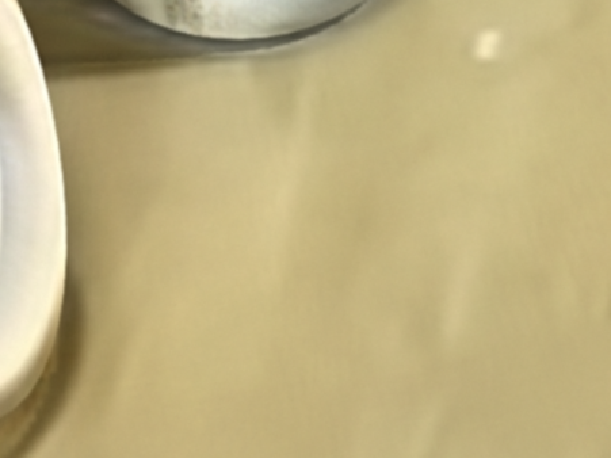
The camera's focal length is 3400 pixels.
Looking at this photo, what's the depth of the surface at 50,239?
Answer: Around 37.5 centimeters
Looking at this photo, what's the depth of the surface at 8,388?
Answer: Around 35.9 centimeters
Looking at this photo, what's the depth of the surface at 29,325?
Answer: Around 36.7 centimeters
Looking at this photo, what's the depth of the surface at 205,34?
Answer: Around 40.6 centimeters
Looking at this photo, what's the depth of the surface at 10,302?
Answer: Around 36.9 centimeters
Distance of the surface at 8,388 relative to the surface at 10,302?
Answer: Around 1.3 centimeters
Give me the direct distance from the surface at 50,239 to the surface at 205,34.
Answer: Around 4.3 centimeters
